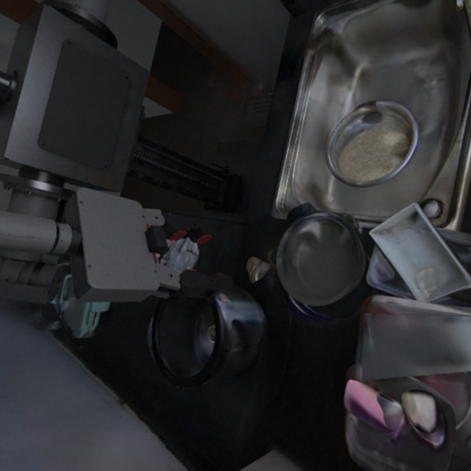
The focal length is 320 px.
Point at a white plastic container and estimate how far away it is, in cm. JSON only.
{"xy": [398, 245], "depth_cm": 57.7}
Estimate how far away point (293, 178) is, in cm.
81.3
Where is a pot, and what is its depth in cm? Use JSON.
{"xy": [334, 252], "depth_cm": 69.4}
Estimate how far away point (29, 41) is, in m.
0.650
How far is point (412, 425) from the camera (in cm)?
39.8
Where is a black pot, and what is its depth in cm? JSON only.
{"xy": [205, 329], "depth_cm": 79.9}
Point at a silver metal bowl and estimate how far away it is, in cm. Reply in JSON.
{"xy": [349, 124], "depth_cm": 85.4}
